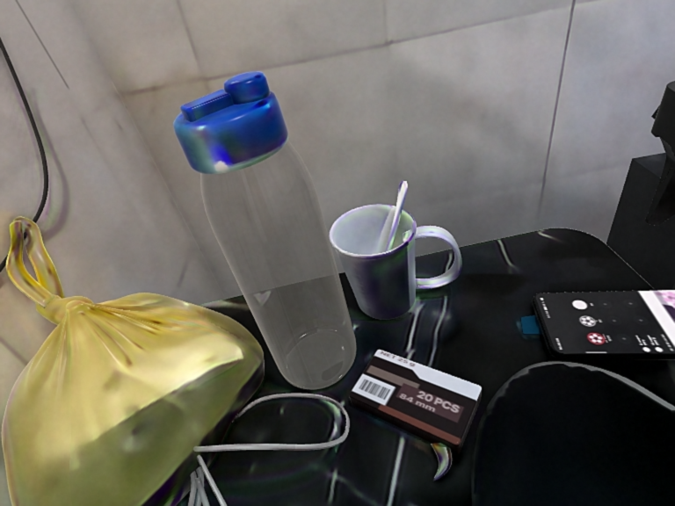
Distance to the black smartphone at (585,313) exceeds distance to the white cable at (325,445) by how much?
3.5 inches.

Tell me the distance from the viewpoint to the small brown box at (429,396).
Around 12.4 inches.

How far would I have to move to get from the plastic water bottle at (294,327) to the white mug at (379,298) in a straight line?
About 4.3 inches apart.

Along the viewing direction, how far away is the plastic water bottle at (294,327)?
The depth is 11.8 inches.

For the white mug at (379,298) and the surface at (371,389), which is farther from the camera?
That would be the white mug at (379,298).

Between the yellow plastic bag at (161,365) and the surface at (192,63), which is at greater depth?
The surface at (192,63) is deeper.

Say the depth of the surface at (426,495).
Its depth is about 10.9 inches.

